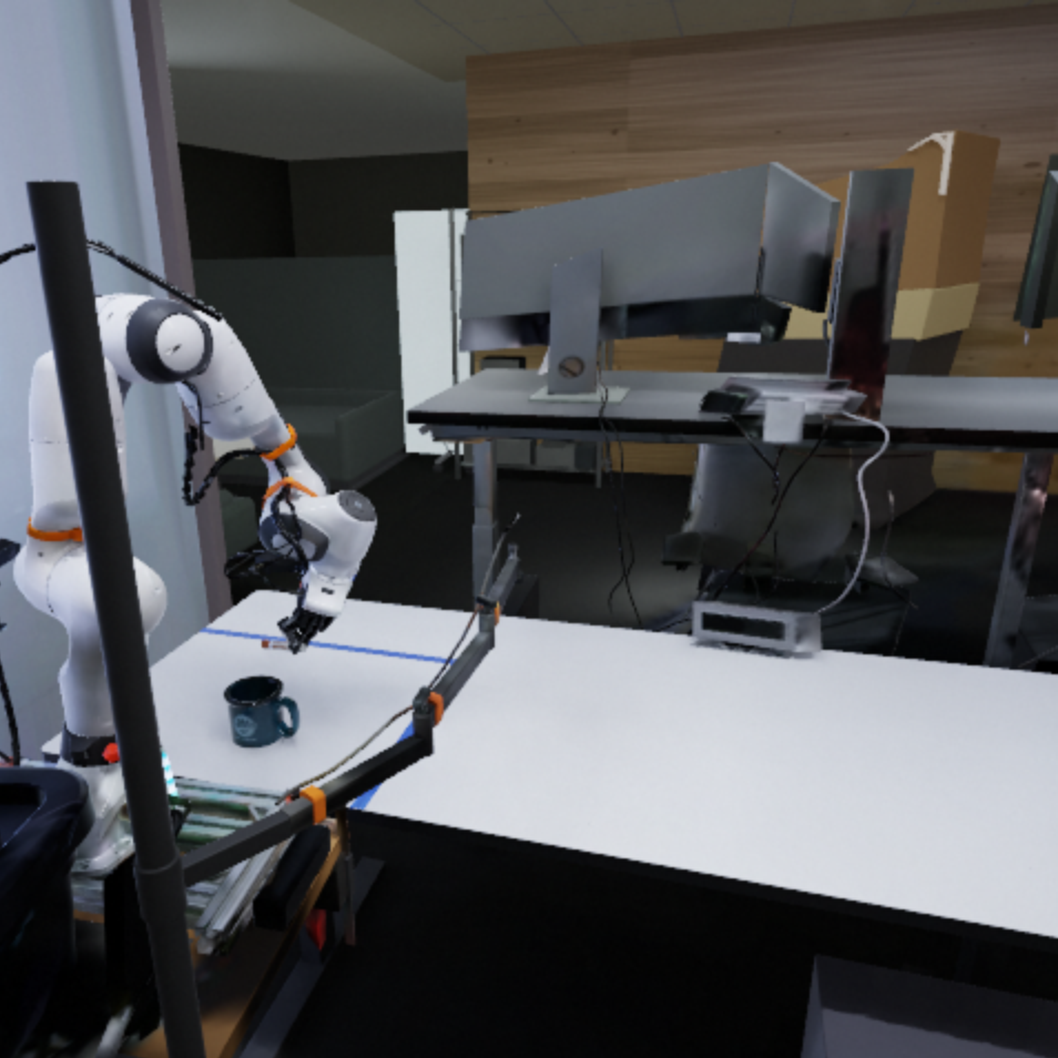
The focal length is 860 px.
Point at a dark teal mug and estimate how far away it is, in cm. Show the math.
Pixel: (251, 728)
Edges: (257, 676), (268, 744)
Apparent span = sqrt((268 - 257)**2 + (744 - 676)**2) = 69 px
Physical span ~ 12.8 cm
Depth = focal length * physical span / apparent span = 860 * 12.8 / 69 = 159.5 cm
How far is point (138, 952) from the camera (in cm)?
92.1
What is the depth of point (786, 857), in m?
1.204
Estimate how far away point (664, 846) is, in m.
1.232
